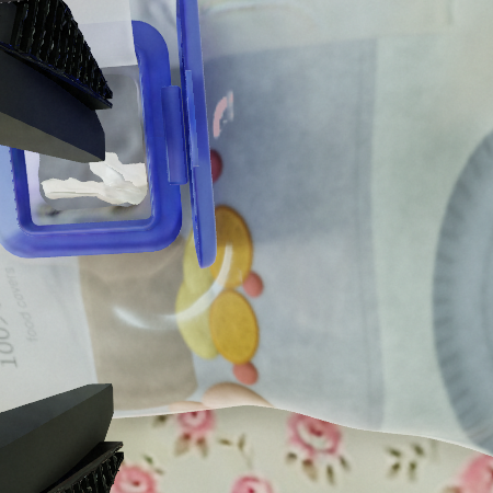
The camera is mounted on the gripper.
Q: Tell me the sideways distance I'd have to cover to line up with the spot at pixel (3, 318). Spell it out.
A: Left: forty-seven millimetres.
Q: What tool-frame translation puts the tip on the spot at pixel (99, 369)? Spell it out.
A: Left: eleven millimetres; down: thirty-four millimetres; forward: ten millimetres.
Q: how far is the spot at pixel (71, 383) off the gripper centerline, left or right? Spell it out.
A: Left: twenty-six millimetres.
Q: Does the hand have to go higher or lower in its camera image to point at the spot at pixel (3, 318)?
A: Down.
Q: fingertips to the spot at pixel (3, 318), forward component along the tool axis only? Spell it out.
A: Eight millimetres.
Q: In the approach direction, what's the distance between the fingertips and the spot at pixel (71, 383)? Spell it out.
A: Seventeen millimetres.
